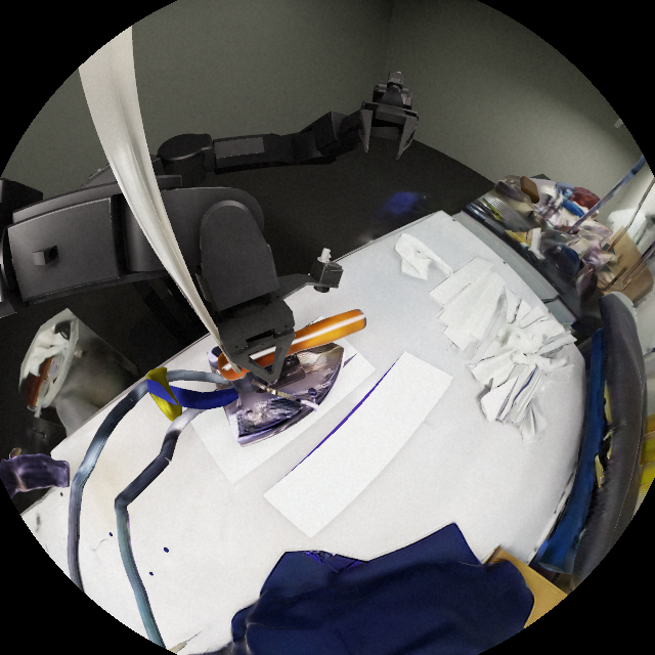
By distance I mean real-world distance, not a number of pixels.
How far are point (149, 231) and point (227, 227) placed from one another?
2.56 inches

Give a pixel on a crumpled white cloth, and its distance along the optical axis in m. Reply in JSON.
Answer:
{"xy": [418, 255], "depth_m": 0.551}

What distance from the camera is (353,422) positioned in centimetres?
35.7

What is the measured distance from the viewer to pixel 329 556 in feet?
0.823

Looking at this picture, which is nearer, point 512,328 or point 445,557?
point 445,557

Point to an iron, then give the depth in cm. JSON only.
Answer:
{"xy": [278, 400], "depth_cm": 32.0}

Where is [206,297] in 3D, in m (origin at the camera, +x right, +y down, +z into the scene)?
(-0.104, -0.026, 0.194)

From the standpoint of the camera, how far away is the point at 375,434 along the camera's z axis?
0.348 m

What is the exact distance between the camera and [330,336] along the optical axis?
0.293 m

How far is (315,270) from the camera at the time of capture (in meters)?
0.254

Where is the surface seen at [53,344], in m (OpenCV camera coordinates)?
(-1.133, 0.070, 0.571)

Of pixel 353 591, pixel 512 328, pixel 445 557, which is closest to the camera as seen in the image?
pixel 353 591

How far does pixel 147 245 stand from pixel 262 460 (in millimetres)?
318

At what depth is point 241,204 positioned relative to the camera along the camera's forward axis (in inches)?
5.93

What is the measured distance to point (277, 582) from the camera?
0.722 feet

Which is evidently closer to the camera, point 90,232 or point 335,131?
point 90,232

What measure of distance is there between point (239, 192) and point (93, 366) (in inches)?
45.48

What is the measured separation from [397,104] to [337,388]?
500 millimetres

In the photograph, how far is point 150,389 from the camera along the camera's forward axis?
0.586ft
